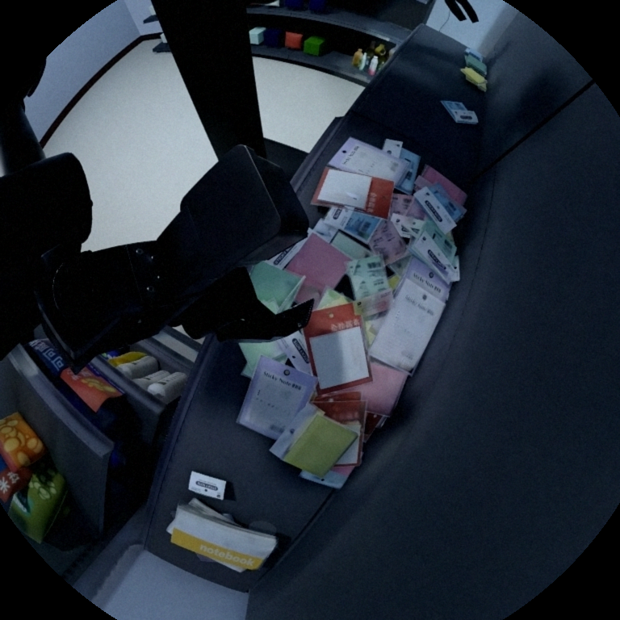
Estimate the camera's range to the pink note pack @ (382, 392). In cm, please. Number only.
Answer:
37.2
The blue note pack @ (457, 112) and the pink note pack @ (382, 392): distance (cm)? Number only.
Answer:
68.5
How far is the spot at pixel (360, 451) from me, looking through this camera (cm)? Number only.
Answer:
36.9
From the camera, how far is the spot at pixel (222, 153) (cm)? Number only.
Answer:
87.4
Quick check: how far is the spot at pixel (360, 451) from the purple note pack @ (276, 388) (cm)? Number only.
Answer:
17.9
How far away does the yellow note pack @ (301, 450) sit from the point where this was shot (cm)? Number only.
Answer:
35.3
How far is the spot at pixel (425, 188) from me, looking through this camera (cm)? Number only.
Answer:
38.2
